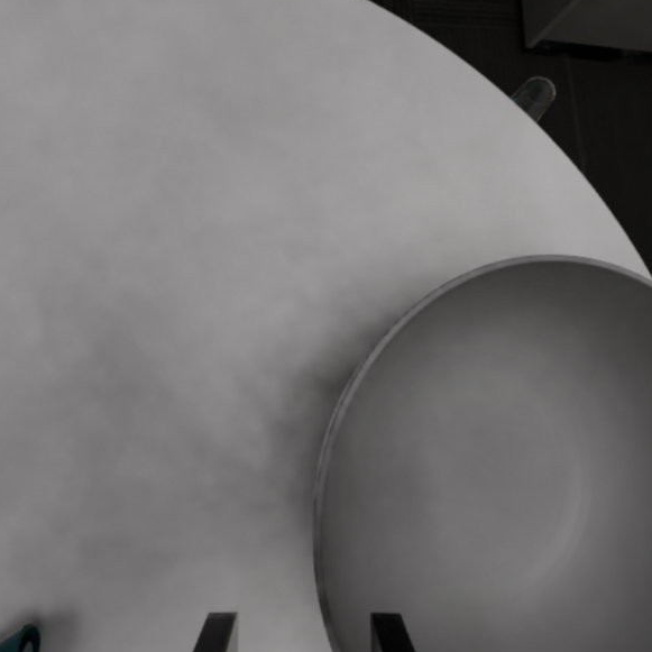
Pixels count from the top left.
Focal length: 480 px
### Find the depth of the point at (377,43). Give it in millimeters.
230 millimeters

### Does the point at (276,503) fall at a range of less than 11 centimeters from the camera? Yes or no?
No

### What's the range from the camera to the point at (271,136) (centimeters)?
21.4 centimeters

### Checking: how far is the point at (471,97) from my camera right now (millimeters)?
240 millimeters

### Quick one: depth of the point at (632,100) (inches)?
46.3 inches

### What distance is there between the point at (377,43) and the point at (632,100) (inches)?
49.5 inches

